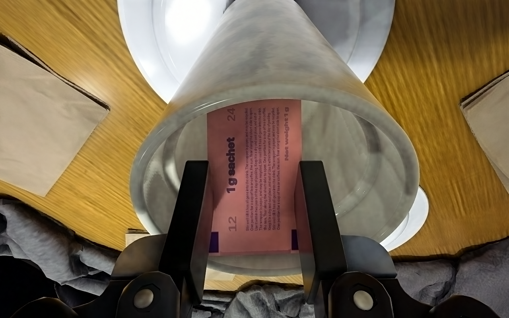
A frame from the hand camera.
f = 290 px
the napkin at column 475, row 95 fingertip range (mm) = 233
